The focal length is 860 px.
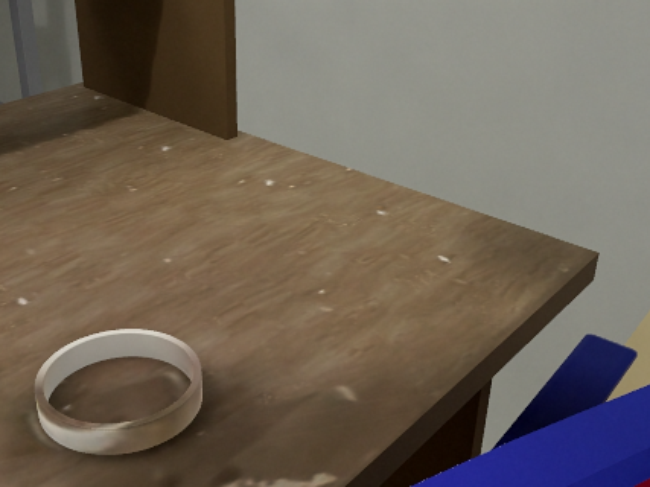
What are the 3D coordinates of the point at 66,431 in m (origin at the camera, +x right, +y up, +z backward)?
(-0.137, -0.100, -0.456)

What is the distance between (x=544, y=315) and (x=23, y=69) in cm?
132.0

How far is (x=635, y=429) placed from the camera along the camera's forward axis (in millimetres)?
306

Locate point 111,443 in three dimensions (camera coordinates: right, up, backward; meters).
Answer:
(-0.113, -0.106, -0.455)

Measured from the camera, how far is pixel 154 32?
34.22 inches

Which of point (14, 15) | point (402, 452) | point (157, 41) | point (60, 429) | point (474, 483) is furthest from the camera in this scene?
point (14, 15)

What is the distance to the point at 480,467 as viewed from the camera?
286mm

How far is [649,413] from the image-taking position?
0.314 metres

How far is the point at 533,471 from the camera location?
28.6 centimetres

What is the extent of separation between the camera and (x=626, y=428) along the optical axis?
0.306 m

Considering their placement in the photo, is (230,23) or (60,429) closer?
(60,429)

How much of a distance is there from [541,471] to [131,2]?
72.3 cm

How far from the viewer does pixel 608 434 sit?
303 mm

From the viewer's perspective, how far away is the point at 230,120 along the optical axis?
0.849 meters

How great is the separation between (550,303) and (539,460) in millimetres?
341

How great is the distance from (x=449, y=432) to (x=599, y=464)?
48.7 cm

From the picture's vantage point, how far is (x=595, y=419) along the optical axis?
0.310 metres

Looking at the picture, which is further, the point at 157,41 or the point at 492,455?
the point at 157,41

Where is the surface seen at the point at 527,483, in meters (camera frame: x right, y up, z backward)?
(0.066, -0.078, -0.281)

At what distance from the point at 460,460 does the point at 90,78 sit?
0.576 metres

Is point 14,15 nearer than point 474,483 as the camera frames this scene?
No

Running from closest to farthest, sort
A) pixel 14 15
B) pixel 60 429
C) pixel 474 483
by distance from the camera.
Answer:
pixel 474 483
pixel 60 429
pixel 14 15

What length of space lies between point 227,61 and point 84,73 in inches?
9.39
